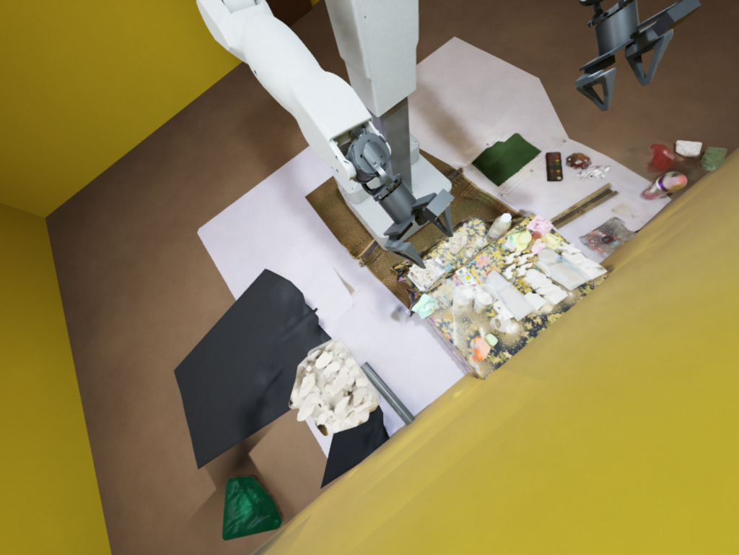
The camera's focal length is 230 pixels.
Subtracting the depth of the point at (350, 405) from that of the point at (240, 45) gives -628 mm.
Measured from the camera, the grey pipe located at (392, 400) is 1211 mm away.
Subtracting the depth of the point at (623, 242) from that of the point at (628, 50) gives -761 mm.
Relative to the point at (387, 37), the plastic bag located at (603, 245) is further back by 635 mm.
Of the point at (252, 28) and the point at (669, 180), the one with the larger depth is the point at (669, 180).
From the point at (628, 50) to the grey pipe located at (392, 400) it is 1381 mm.
